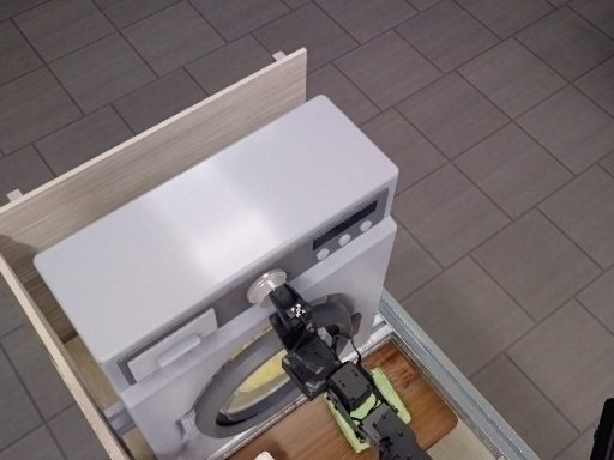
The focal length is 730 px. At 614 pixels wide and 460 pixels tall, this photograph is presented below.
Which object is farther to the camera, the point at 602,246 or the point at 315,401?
the point at 602,246

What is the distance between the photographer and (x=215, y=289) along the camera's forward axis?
734 mm

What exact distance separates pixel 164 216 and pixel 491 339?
1.595 m

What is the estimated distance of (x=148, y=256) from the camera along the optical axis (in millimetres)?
750

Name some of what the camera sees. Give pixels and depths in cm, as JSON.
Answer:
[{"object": "washing machine soap drawer", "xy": [144, 365], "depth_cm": 74.3}]

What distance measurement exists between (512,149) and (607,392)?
88.7cm

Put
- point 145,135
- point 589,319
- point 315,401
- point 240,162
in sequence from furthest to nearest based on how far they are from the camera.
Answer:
1. point 589,319
2. point 315,401
3. point 145,135
4. point 240,162

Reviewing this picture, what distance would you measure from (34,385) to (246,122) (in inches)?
49.36

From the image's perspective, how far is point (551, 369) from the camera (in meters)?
2.123

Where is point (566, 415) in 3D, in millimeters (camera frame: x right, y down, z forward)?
(732, 523, 2053)

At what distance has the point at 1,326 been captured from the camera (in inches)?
85.03

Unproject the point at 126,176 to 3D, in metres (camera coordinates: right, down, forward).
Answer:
(-0.277, -0.082, 1.116)

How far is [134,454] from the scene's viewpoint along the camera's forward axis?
125.3 centimetres

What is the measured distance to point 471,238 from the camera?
234.9cm

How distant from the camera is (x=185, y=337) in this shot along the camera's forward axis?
75.5 cm

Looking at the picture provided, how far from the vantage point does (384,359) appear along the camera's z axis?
121.0 centimetres

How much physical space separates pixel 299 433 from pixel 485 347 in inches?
45.08

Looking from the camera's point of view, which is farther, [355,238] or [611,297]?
[611,297]
